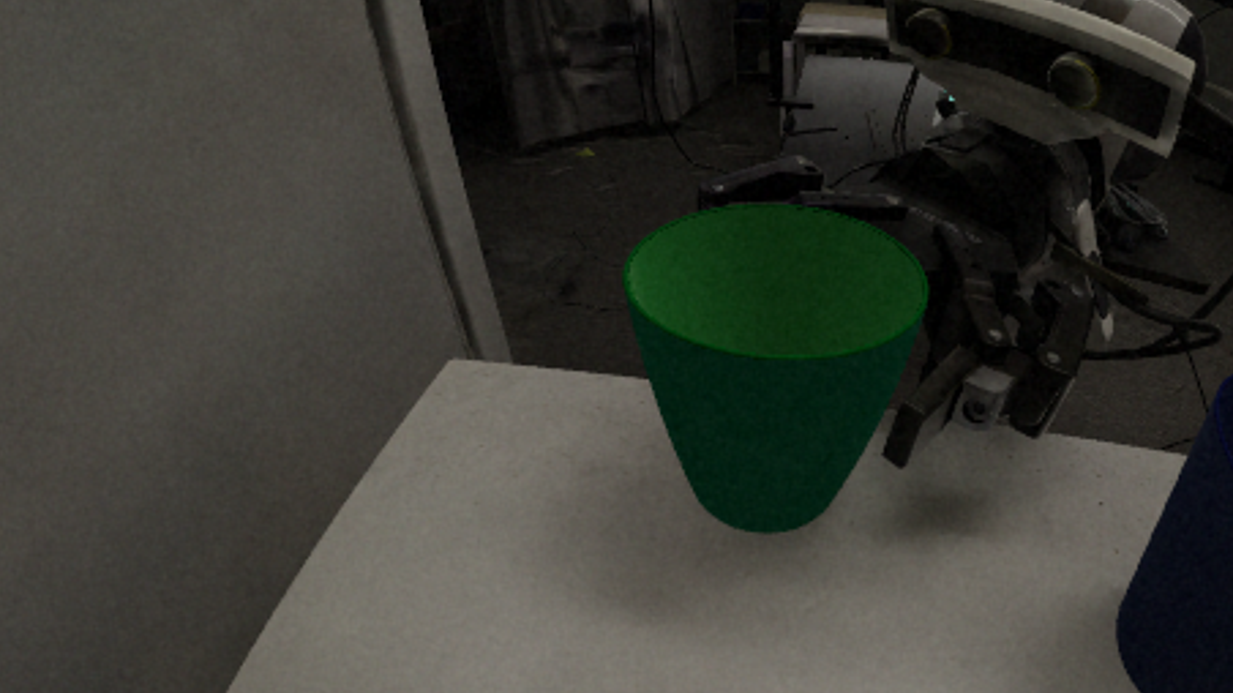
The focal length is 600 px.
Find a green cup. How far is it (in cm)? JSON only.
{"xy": [737, 336], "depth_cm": 19.8}
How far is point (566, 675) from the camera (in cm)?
15.6
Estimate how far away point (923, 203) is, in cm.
21.0
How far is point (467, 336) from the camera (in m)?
0.428
